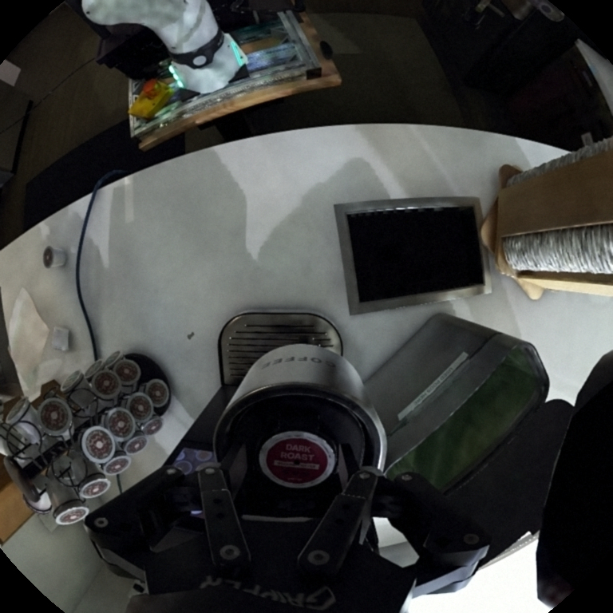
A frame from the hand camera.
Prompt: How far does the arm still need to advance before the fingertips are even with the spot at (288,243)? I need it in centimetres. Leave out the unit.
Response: 27.0

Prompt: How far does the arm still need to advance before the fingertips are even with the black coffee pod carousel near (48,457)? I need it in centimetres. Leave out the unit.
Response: 4.4

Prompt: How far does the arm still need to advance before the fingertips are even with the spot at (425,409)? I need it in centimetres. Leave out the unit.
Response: 12.7

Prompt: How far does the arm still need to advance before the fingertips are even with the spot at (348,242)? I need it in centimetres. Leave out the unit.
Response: 26.7

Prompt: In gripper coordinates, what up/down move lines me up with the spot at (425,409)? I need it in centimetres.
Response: 2.1 down

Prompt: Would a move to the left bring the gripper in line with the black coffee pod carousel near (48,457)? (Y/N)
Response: Y

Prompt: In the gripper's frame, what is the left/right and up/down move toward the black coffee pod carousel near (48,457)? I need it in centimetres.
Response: 32.5 left; 10.1 down

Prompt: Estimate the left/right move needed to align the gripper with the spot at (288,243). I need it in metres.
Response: 0.020 left

